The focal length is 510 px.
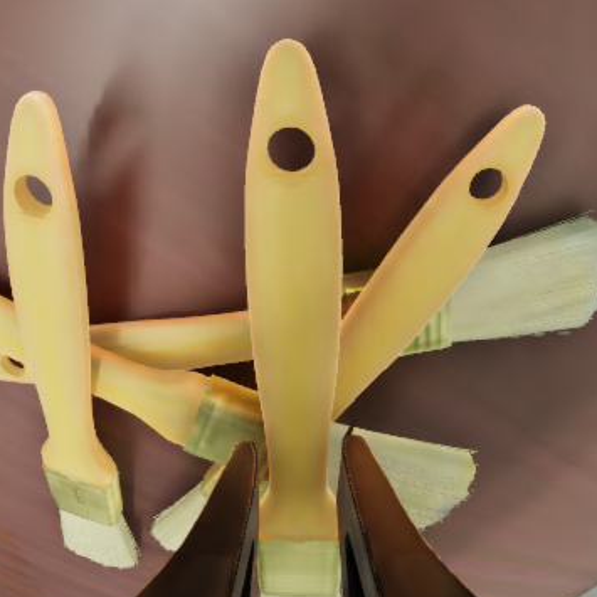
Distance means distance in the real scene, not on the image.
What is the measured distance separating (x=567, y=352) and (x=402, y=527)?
0.093 meters

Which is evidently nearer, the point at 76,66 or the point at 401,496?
the point at 76,66

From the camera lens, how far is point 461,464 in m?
0.112

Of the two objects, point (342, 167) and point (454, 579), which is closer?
point (454, 579)

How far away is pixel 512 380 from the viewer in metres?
0.139

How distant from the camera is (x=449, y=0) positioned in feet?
0.283

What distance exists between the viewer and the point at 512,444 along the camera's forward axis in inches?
6.06

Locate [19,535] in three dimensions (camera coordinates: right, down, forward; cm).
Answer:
(-11.4, 10.3, 17.5)

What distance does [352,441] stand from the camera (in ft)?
0.313

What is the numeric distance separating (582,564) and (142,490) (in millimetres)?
224

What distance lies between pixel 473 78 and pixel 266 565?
0.122m

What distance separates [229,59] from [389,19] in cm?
3.3

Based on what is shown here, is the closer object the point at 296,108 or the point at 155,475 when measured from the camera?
the point at 296,108

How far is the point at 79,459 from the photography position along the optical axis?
11.8cm

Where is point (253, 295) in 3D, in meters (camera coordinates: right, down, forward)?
(-0.008, -0.001, 0.085)

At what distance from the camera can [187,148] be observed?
10.0cm

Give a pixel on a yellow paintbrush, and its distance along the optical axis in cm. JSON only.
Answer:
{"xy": [300, 508], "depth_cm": 10.5}

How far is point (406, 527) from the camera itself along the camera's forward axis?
0.070 meters
